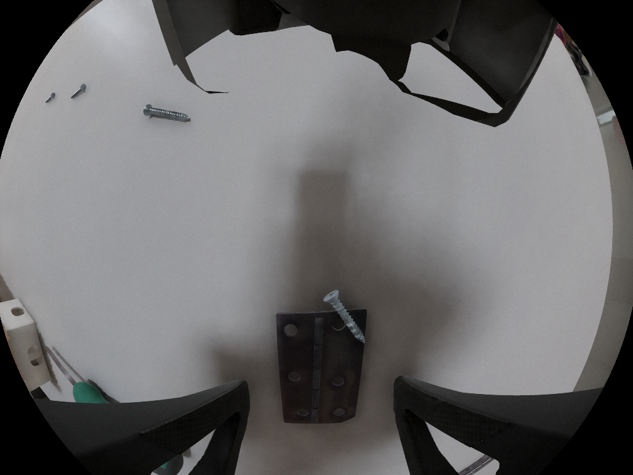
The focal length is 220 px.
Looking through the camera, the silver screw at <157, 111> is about 8.1 centimetres away.
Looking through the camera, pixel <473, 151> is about 8.5 centimetres away.
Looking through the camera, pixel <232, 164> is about 8.5 centimetres away.
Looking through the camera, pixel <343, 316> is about 7.9 centimetres away.
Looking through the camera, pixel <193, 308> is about 8.6 centimetres away.
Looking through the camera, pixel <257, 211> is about 8.6 centimetres away.
